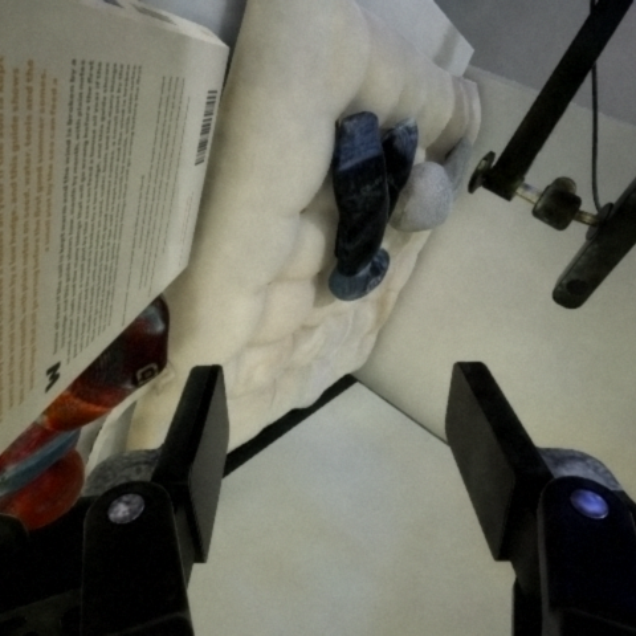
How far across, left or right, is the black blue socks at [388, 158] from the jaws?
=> Right 5.6cm
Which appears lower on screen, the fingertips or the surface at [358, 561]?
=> The surface at [358, 561]
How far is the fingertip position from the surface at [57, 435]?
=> 25.3cm
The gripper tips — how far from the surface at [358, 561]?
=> 39.8cm
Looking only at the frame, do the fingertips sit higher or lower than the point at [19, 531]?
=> Higher
